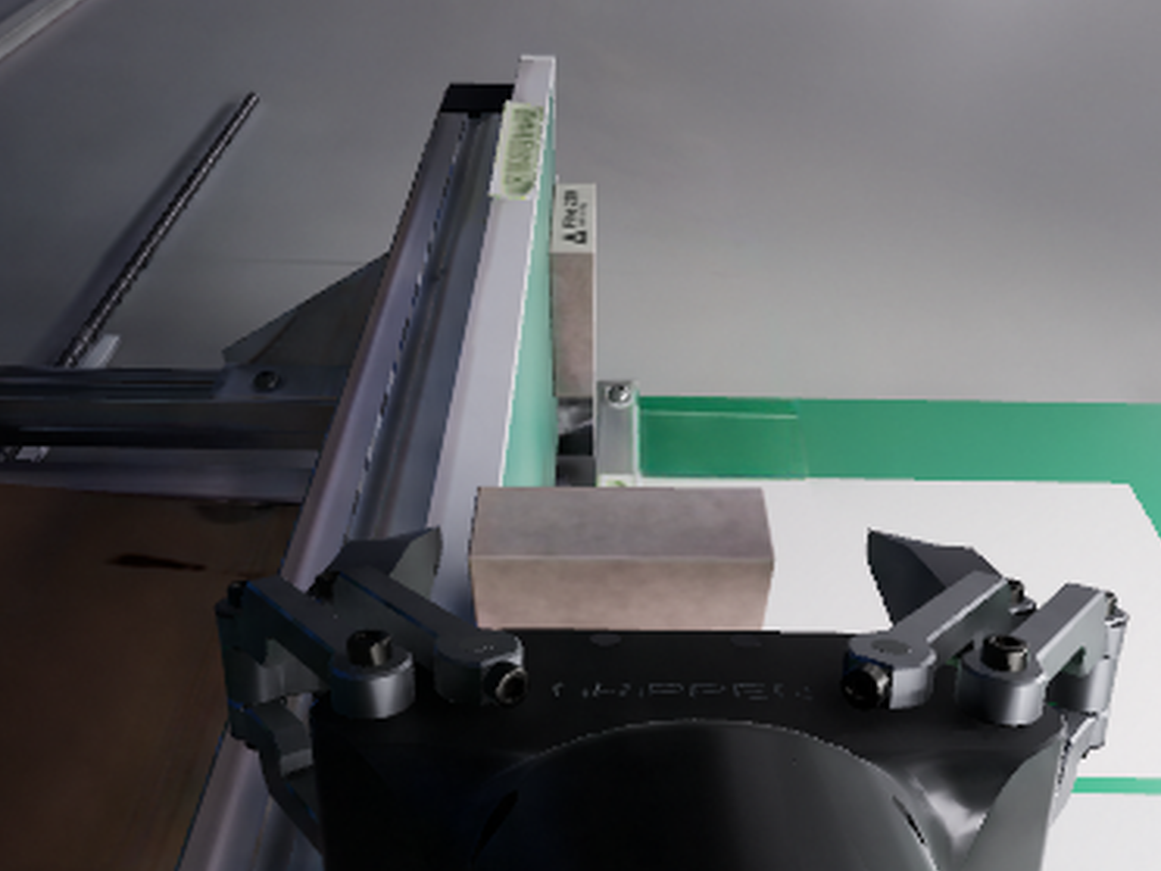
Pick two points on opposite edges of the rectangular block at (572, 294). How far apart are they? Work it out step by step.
True size: about 11.7 cm
Edge pixels: (572, 184), (572, 396)
Size in the image = 396 - 184 = 212 px
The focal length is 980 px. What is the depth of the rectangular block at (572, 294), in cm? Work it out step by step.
Distance = focal length * true size / size in the image = 980 * 11.7 / 212 = 54.1 cm
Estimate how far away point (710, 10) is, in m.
1.555
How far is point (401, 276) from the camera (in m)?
0.383
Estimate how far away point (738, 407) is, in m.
0.661
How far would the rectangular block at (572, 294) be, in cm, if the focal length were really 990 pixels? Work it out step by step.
Distance = focal length * true size / size in the image = 990 * 11.7 / 212 = 54.6 cm
